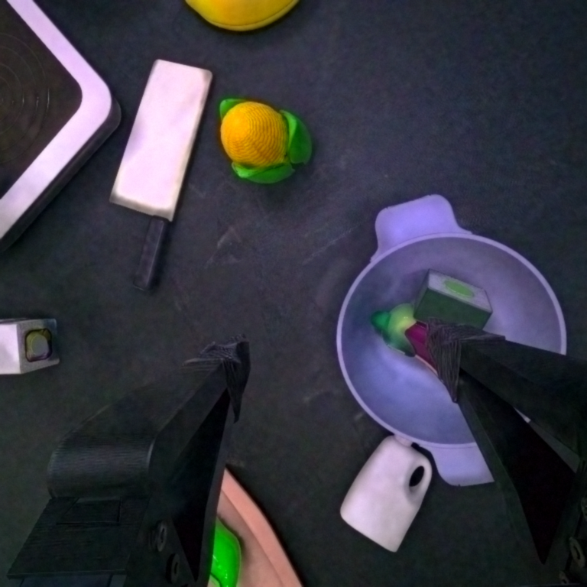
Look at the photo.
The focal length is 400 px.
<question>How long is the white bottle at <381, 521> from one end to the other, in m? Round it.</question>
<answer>A ruler laid along the white bottle at <381, 521> would read about 0.06 meters.</answer>
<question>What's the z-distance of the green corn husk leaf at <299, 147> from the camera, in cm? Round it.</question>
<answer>The camera is separated from the green corn husk leaf at <299, 147> by 24 centimeters.</answer>
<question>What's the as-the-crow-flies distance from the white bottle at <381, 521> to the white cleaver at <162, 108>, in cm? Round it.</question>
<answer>The distance of the white bottle at <381, 521> from the white cleaver at <162, 108> is about 32 centimeters.</answer>
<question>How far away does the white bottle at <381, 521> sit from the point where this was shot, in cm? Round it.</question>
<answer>The distance from the camera to the white bottle at <381, 521> is 25 centimeters.</answer>
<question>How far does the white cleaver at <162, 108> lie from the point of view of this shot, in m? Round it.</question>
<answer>Measured from the camera, the white cleaver at <162, 108> is 0.30 meters away.</answer>
